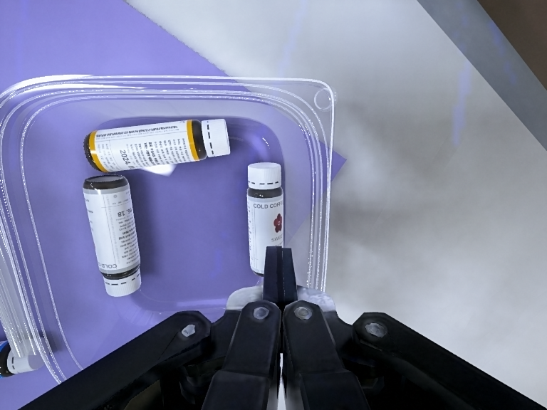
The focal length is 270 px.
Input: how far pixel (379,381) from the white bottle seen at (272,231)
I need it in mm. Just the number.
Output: 111
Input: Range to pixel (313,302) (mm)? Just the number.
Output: 88
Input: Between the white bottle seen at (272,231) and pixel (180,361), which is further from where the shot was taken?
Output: white bottle seen at (272,231)
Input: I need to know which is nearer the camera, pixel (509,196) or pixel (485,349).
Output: pixel (509,196)
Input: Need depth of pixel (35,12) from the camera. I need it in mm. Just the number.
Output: 143
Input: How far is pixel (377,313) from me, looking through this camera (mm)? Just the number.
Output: 76
